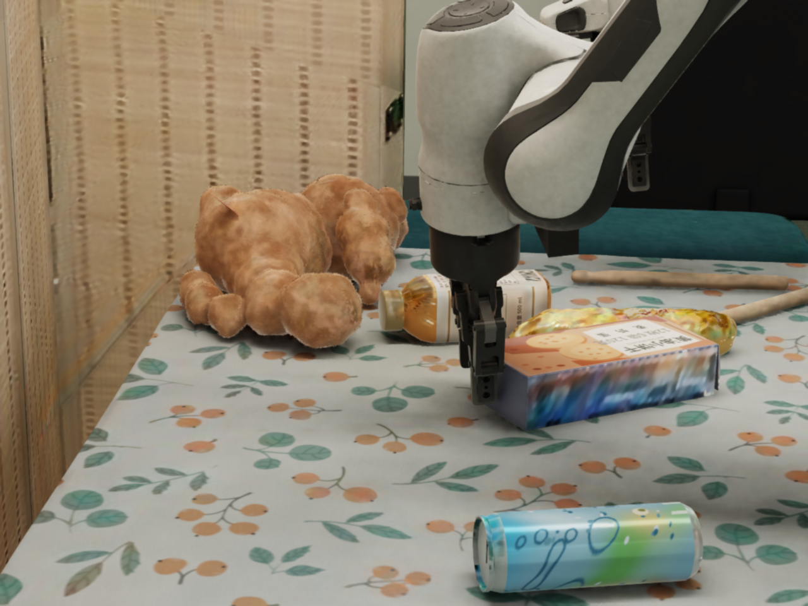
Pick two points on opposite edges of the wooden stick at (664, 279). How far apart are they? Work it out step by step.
True span ≈ 23.6 cm
Endpoints: (570, 276), (788, 283)
Apparent span = √((788 − 570)² + (283 − 276)²) = 218 px
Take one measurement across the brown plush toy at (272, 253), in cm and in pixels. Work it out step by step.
True span ≈ 20.7 cm
Endpoints: (193, 244), (394, 269)
Apparent span = √((394 − 193)² + (269 − 244)²) = 203 px
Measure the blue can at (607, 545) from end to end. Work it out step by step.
True span ≈ 15.4 cm
Endpoints: (472, 554), (702, 540)
Apparent span = √((702 − 472)² + (554 − 540)²) = 230 px
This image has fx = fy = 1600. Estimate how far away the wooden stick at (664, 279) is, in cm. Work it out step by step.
Depth = focal length × true span ÷ apparent span = 1600 × 23.6 ÷ 218 = 173.2 cm
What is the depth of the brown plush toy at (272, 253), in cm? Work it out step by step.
Depth = focal length × true span ÷ apparent span = 1600 × 20.7 ÷ 203 = 163.2 cm
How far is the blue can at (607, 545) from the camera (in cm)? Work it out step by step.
Depth = focal length × true span ÷ apparent span = 1600 × 15.4 ÷ 230 = 107.1 cm
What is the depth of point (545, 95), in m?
1.148
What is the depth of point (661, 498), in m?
1.228
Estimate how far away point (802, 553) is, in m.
1.143
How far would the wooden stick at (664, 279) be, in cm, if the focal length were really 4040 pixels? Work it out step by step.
Depth = focal length × true span ÷ apparent span = 4040 × 23.6 ÷ 218 = 437.4 cm
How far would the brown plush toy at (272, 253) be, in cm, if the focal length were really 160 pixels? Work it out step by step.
Depth = focal length × true span ÷ apparent span = 160 × 20.7 ÷ 203 = 16.3 cm
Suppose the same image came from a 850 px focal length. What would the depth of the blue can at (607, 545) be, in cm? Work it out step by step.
Depth = focal length × true span ÷ apparent span = 850 × 15.4 ÷ 230 = 56.9 cm
